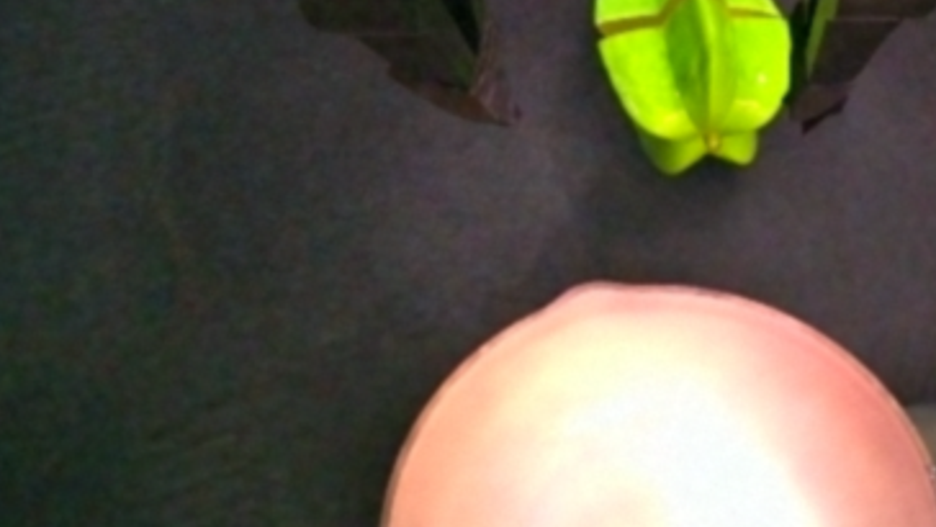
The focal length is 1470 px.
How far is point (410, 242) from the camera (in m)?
0.374
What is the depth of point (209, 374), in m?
0.352
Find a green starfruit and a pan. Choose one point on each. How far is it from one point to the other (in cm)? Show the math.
Green starfruit: at (667, 70), depth ~ 36.5 cm
Pan: at (716, 502), depth ~ 33.8 cm
Difference across the image ~ 10.3 cm
Depth difference = 36.5 - 33.8 = 2.7 cm
Straight-line distance = sqrt(difference across the image**2 + depth difference**2) = sqrt(10.3**2 + 2.7**2) = 10.6 cm
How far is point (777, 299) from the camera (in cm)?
37.0
